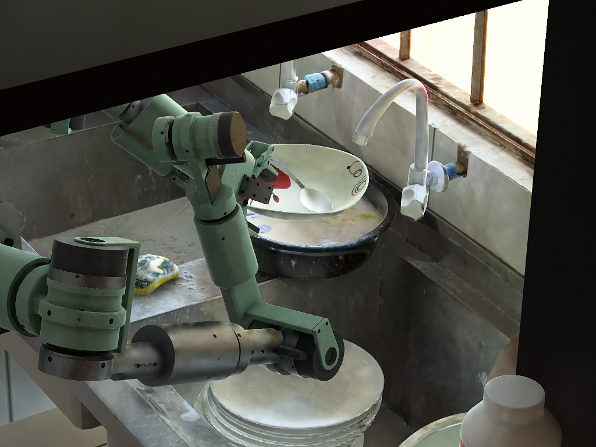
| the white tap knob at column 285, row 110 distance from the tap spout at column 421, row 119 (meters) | 0.3 |
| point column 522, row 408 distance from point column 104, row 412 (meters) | 1.0 |
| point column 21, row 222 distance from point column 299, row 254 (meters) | 0.7 |
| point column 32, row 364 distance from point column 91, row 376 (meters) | 1.1 |
